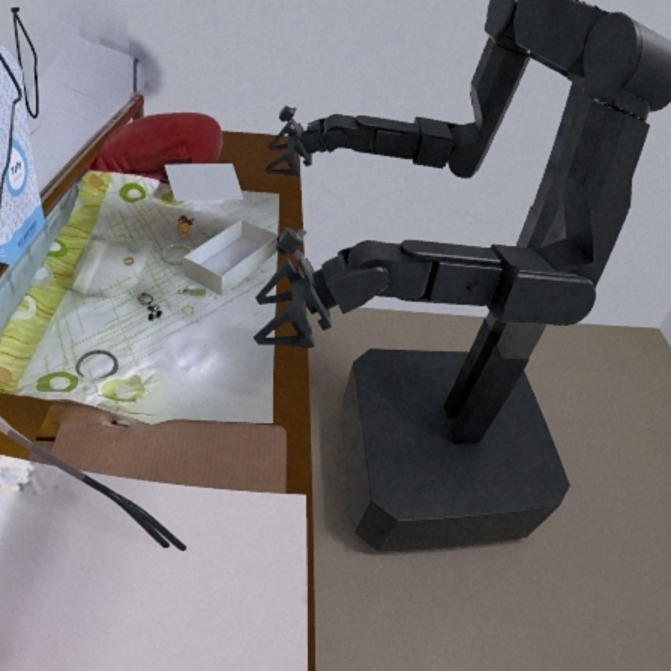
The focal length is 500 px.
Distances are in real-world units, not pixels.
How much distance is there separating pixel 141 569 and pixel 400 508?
892mm

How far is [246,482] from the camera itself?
62.5 centimetres

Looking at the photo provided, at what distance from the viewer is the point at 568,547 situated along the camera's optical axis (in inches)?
56.18

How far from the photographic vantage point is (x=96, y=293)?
0.87 meters

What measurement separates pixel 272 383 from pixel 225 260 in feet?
1.14

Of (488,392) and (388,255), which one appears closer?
(388,255)

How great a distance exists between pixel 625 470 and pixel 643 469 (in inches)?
3.91

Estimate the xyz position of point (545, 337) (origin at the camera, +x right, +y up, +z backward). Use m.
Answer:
(0.977, -0.028, -2.186)

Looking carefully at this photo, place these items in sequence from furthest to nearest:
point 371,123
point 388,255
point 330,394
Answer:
point 330,394 > point 371,123 > point 388,255

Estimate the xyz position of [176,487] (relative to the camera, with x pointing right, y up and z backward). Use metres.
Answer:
(-0.162, -0.163, -0.490)

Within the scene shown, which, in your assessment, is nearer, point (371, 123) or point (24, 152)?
point (24, 152)

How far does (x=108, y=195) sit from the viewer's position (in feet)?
3.61

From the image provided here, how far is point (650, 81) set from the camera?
51.7 cm

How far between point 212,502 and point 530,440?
1.19 m

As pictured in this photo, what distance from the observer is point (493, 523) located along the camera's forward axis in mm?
1274

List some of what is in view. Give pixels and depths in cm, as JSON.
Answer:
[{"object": "green patterned white cloth", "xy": [77, 293], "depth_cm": 85.9}, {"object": "large white flat sheet", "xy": [89, 658], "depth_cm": 34.1}, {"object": "white cardboard box", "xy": [236, 255], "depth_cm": 102.1}, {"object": "white flat rectangle", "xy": [183, 186], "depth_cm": 113.3}]

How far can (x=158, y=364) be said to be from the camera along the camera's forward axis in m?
0.78

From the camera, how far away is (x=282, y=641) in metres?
0.40
